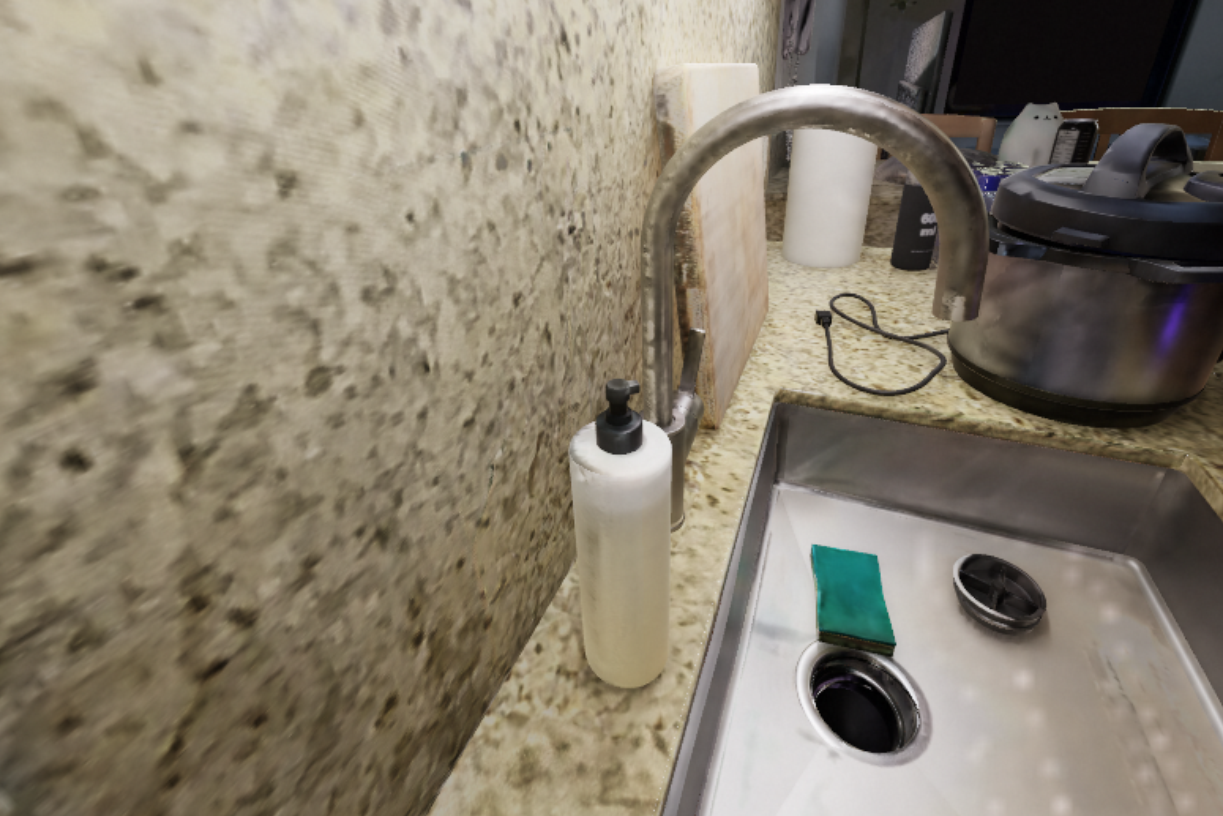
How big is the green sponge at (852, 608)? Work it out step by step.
True size ≈ 11.1 cm
Edges: (848, 549), (856, 650)
Size in pixels = sqrt((856 - 848)^2 + (650 - 549)^2) = 101 px
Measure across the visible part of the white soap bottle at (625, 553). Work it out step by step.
True size ≈ 5.6 cm
Edges: (577, 555), (670, 553)
Size in pixels = sqrt((670 - 577)^2 + (555 - 553)^2) = 93 px
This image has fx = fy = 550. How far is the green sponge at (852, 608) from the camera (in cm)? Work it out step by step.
Distance from the camera = focal length * true size / size in pixels = 550 * 11.1 / 101 = 60.4 cm
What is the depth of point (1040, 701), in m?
0.49
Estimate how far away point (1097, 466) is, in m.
0.59
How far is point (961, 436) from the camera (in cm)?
63.7
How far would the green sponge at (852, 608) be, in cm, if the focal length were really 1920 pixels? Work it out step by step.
Distance from the camera = focal length * true size / size in pixels = 1920 * 11.1 / 101 = 211.0 cm
